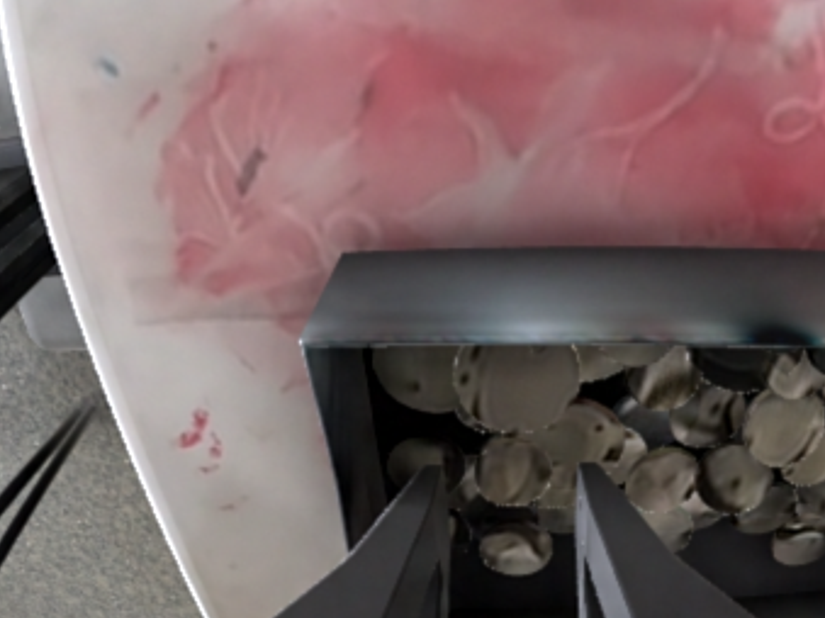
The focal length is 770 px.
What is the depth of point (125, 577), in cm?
140.7
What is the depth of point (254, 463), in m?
0.136
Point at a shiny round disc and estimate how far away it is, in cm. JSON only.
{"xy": [522, 473], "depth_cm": 12.5}
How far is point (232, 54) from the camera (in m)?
0.095
